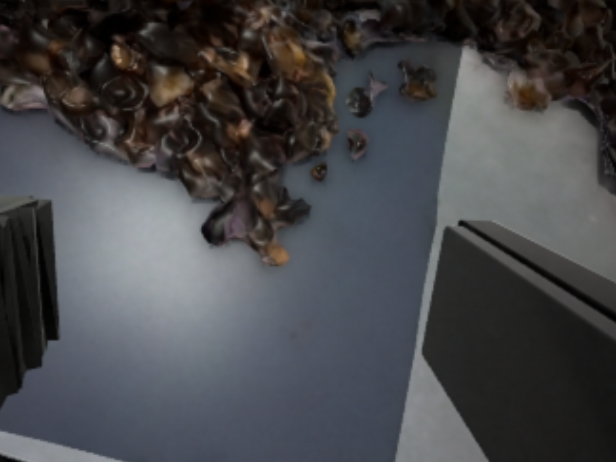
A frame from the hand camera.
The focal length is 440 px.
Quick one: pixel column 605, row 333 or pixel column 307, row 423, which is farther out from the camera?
It would be pixel column 307, row 423.
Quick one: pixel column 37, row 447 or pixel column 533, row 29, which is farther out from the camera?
It would be pixel column 533, row 29.
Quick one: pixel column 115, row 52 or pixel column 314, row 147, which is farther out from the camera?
It would be pixel column 314, row 147.
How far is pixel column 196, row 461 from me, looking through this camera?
Looks like 372 mm.
